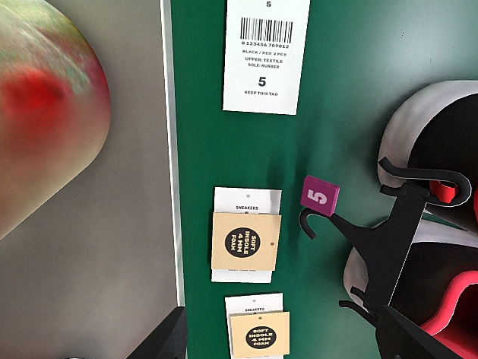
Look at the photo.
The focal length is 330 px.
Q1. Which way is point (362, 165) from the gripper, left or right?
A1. Right.

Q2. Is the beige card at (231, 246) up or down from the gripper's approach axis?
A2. Down.

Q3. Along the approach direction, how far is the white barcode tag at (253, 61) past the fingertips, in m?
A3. 0.119 metres.

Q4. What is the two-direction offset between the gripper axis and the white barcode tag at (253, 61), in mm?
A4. 10 millimetres to the left, 79 millimetres up.

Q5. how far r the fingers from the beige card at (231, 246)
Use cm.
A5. 12.7 centimetres.

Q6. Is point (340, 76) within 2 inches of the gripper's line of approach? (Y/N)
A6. N.

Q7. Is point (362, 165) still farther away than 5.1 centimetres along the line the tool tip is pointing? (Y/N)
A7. Y.

